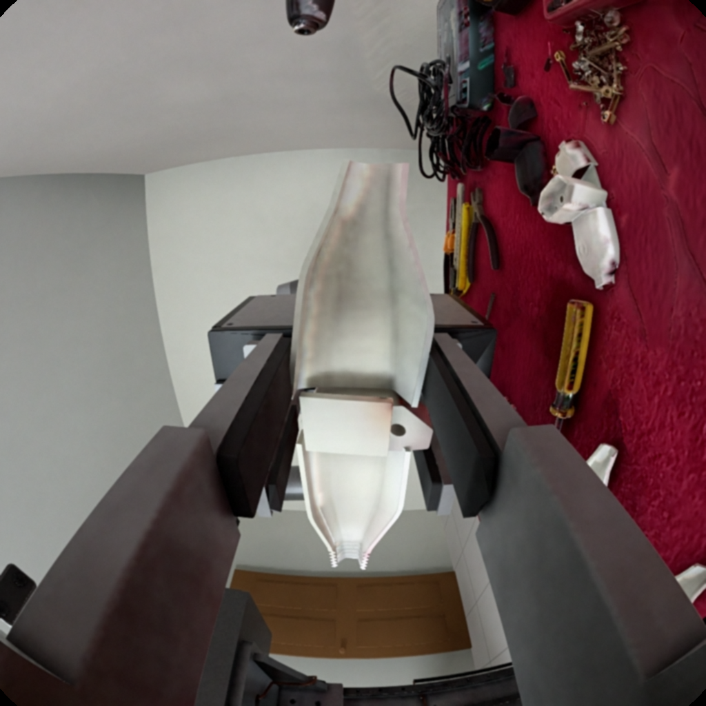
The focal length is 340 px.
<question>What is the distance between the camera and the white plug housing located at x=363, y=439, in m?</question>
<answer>0.081 meters.</answer>
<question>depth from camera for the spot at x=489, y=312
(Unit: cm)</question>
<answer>34.2 centimeters.</answer>
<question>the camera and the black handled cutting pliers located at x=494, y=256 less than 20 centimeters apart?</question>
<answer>No.</answer>
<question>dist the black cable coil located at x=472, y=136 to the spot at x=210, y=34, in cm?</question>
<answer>65.5 centimeters.</answer>
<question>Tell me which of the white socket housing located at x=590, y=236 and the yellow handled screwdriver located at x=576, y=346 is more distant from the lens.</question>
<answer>The yellow handled screwdriver.</answer>
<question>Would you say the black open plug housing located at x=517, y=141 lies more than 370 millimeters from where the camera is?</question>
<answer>No.</answer>
